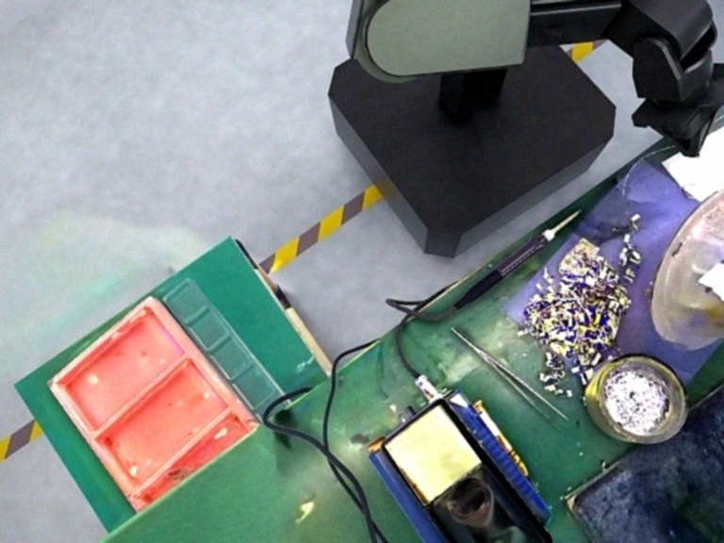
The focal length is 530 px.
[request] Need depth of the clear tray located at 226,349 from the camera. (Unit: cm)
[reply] 104.1 centimetres
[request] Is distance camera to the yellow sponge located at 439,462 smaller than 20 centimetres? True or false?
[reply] false
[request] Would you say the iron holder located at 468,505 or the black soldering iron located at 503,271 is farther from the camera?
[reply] the black soldering iron
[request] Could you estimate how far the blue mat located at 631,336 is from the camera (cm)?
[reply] 67.4 centimetres
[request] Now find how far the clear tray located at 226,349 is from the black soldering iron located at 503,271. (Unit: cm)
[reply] 58.9 centimetres
